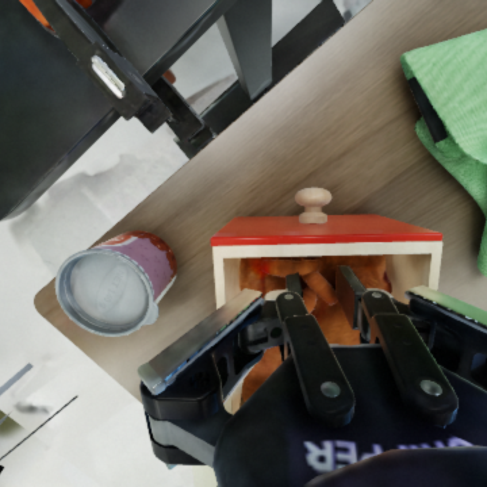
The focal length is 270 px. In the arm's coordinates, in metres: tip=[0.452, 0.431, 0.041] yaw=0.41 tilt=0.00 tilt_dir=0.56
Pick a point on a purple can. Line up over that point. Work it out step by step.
Purple can: pixel (156, 263)
Going straight down, the gripper lands at: (306, 253)
Offset right in the image ≈ -0.114 m
Offset up in the image ≈ 0.005 m (measured parallel to the ground, though from here the point appears below the landing spot)
Image right, in the arm's axes = (cos(yaw), sin(yaw)) = (cos(0.41), sin(0.41)) = (0.917, 0.399)
Image up, in the arm's axes = (-sin(yaw), cos(yaw)) = (-0.399, 0.917)
Move = offset right × image right + offset up × image up = -0.114 × (0.917, 0.399) + 0.005 × (-0.399, 0.917) = (-0.107, -0.041) m
Goal = tip + move = (0.452, 0.431) + (-0.107, -0.041) = (0.345, 0.390) m
Distance to move = √((-0.107)² + (-0.041)²) = 0.115 m
Lined up before moving (within 0.02 m)? 0.115 ≥ 0.02, so no
